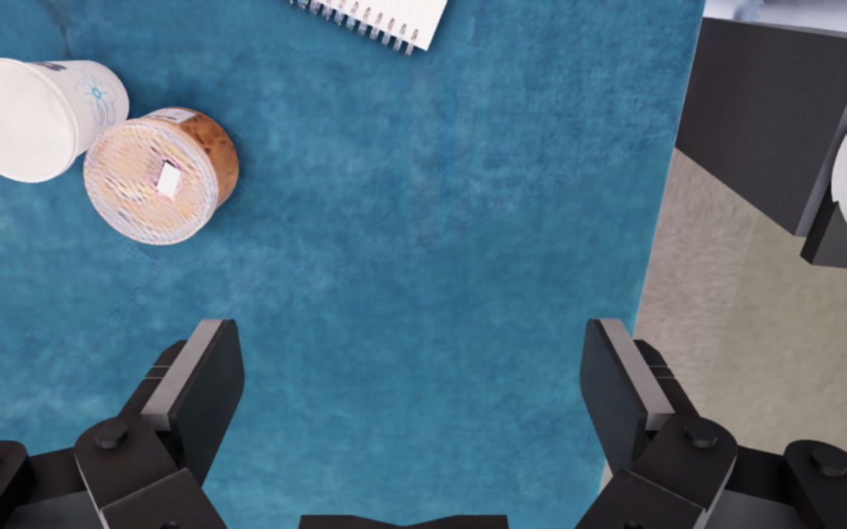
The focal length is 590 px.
Measured from the camera, the white spiral notebook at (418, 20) is 37.9 centimetres away.
Distance from the fingertips to the surface at (392, 219): 30.9 centimetres.
To center the surface at (250, 11) on the tool axis, the gripper moves 11.3 centimetres to the left and 6.5 centimetres up.
Measured at the fingertips, my distance to the surface at (519, 296) is 33.7 centimetres.
Ignoring sideways offset, the surface at (250, 11) is ahead of the fingertips along the tool axis by 30.0 centimetres.
